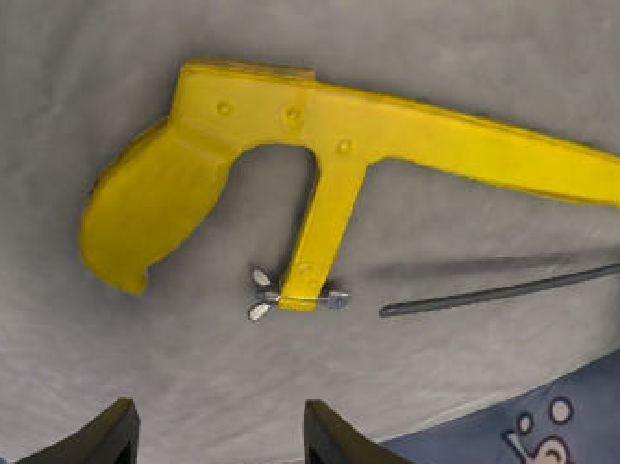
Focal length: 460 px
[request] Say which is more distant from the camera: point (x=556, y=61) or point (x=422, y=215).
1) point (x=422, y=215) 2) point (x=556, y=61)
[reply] 1)
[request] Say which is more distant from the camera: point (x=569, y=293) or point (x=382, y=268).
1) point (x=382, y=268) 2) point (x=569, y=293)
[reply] 2)
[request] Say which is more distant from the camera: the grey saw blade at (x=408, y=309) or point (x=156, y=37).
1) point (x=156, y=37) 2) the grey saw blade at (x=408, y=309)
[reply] 2)
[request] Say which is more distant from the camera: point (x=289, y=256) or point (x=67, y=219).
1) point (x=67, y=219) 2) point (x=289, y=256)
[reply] 2)
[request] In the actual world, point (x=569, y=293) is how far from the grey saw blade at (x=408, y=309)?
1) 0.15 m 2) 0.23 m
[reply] 1)
